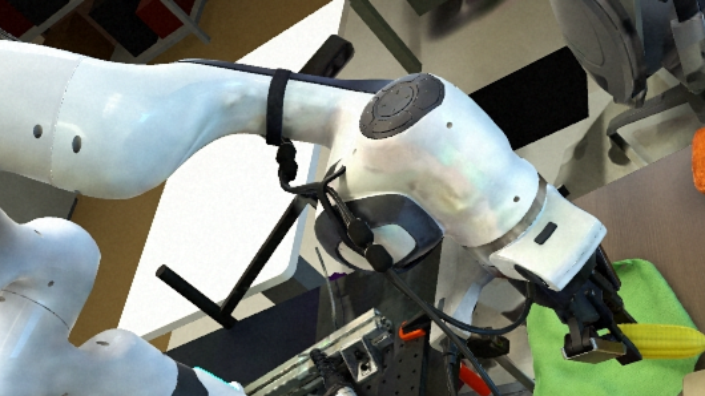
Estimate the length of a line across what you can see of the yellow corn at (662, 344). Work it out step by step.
Physical span ≈ 3.2 cm
Endpoints: (662, 324), (662, 358)
Span in the image = 358 − 324 = 34 px
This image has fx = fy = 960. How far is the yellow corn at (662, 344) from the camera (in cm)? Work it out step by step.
Depth = focal length × physical span ÷ span in the image = 960 × 3.2 ÷ 34 = 90.4 cm
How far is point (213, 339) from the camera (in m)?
1.649
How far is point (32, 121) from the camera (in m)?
0.741
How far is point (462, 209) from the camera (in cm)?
74.4
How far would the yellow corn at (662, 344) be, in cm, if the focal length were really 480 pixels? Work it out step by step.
Depth = focal length × physical span ÷ span in the image = 480 × 3.2 ÷ 34 = 45.2 cm
